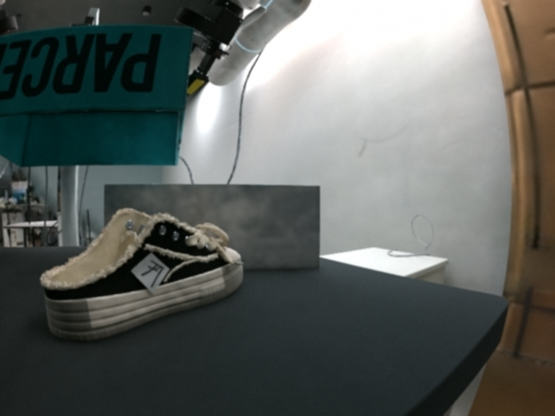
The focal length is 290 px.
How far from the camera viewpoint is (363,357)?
19.2 centimetres

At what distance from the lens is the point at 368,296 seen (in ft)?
1.096

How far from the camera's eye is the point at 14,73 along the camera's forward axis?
26.6 centimetres

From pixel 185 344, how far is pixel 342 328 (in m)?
0.141

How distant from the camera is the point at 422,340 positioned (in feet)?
0.684

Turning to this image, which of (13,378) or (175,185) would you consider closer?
(13,378)

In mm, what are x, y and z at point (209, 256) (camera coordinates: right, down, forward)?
(-77, 55, 320)

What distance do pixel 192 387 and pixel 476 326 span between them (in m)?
0.255

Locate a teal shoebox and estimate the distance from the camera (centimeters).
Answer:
(144,79), 34.2 centimeters

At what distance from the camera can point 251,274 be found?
444 mm

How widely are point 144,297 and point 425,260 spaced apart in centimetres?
115.3

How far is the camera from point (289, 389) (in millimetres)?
156

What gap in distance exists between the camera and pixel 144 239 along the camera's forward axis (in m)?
0.246

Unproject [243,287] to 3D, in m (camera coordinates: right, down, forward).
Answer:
(-0.045, 0.106, 0.372)

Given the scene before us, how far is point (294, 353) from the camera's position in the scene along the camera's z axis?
203mm

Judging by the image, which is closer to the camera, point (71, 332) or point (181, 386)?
point (181, 386)

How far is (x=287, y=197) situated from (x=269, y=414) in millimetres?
367

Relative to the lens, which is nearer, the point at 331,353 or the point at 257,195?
the point at 331,353
